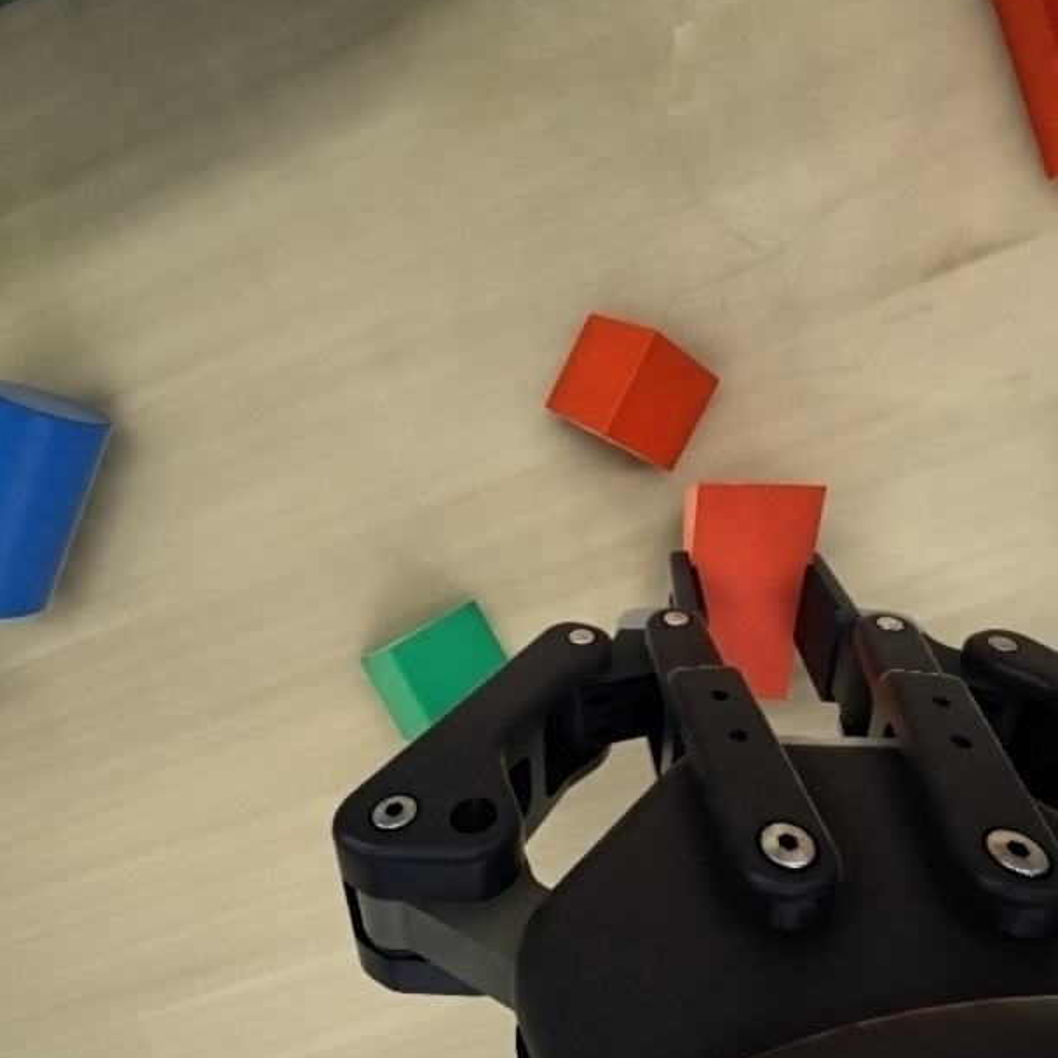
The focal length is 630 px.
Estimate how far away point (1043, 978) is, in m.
0.063
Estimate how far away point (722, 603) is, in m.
0.159
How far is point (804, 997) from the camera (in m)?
0.061
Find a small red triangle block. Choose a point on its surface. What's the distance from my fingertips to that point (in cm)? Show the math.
Where the fingertips would meet: at (741, 583), depth ~ 16.9 cm
Small red triangle block: at (612, 356), depth ~ 16.5 cm
Forward = object depth - fingertip depth = 16.5 - 16.9 = -0.4 cm
Right of the fingertips ~ -3.4 cm
Down from the fingertips ~ -5.9 cm
Distance = sqrt(forward**2 + right**2 + down**2) = sqrt((-0.4)**2 + (-3.4)**2 + (-5.9)**2) = 6.8 cm
